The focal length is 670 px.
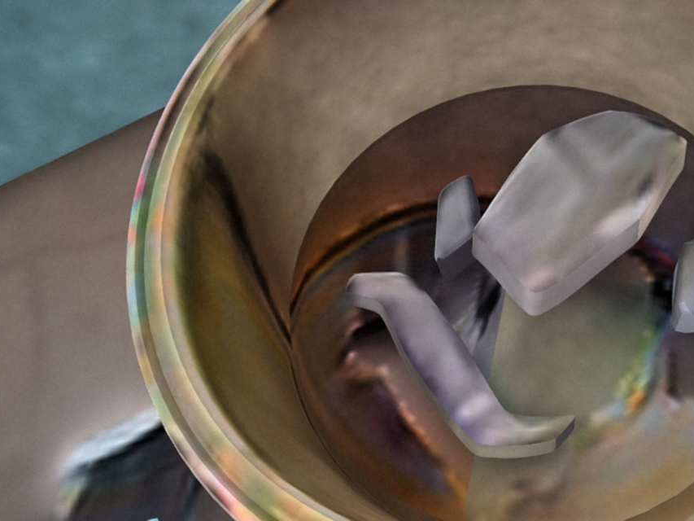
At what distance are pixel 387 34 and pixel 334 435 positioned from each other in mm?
113

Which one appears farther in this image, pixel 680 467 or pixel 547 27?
pixel 547 27

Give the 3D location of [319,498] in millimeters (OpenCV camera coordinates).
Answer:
(-5, 42, 119)

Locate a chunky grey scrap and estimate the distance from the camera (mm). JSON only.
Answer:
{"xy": [581, 181], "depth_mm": 147}

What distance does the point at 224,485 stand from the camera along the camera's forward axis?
114mm

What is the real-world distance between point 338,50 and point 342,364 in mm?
87

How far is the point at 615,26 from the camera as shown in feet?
0.587

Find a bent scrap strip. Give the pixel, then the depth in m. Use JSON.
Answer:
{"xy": [460, 378], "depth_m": 0.160}

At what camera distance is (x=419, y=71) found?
207 millimetres

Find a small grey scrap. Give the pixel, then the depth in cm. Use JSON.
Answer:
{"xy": [464, 197], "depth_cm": 17.0}

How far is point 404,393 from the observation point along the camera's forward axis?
17.3 cm

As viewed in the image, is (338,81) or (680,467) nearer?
(680,467)

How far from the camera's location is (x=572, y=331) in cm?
16.6

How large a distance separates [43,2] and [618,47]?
175 millimetres

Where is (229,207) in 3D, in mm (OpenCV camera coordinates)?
(-30, -13, 171)

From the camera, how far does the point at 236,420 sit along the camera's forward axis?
0.426ft

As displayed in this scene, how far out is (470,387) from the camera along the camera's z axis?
15.9 centimetres

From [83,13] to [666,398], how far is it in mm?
208

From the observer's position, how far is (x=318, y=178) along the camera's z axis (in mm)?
212

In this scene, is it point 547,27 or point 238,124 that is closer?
point 238,124
